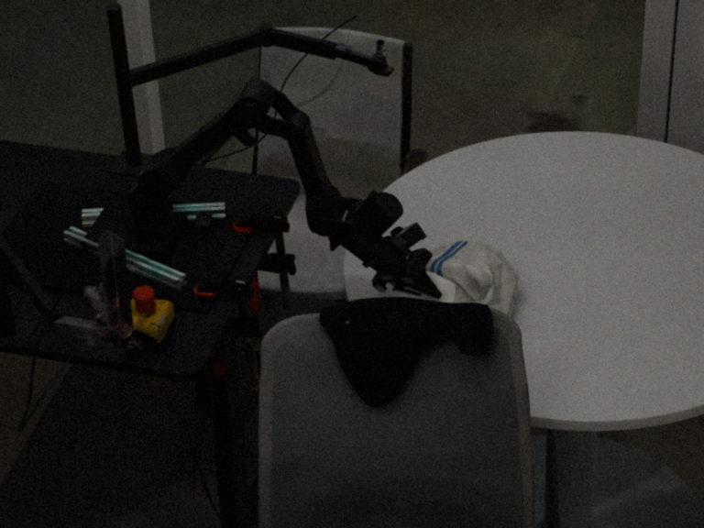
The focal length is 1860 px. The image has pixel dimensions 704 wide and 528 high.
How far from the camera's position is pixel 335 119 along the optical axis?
13.775 feet

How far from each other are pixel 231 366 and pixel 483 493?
0.666 m

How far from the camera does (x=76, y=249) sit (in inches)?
135.07

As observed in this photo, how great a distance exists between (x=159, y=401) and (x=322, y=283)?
0.599 m

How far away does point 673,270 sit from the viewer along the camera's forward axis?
11.485ft

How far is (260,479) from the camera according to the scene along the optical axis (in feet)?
10.000

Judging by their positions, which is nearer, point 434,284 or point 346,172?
point 434,284

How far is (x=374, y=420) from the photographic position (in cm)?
306.0

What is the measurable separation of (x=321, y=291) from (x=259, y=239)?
0.541 meters

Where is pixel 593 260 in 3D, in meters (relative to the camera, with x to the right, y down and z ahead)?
(0.458, -0.006, 3.535)

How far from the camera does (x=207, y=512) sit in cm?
404.6

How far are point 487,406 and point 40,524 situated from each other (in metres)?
1.385

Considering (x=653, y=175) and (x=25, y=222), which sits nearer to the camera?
(x=25, y=222)

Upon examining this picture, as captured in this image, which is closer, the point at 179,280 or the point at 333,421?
the point at 333,421

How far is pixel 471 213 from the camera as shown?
367.5cm

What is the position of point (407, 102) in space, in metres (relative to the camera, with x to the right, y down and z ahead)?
(0.123, -0.358, 4.123)

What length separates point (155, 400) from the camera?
14.283 ft
